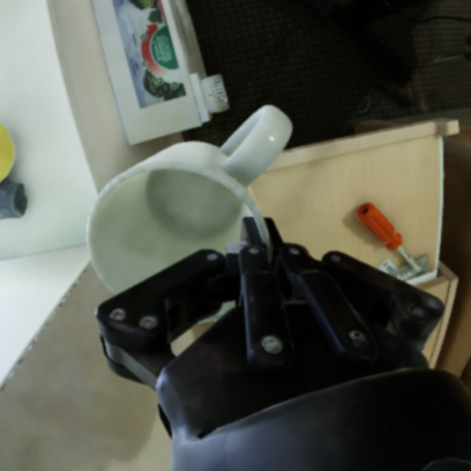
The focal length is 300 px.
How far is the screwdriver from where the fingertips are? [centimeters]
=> 28.1cm
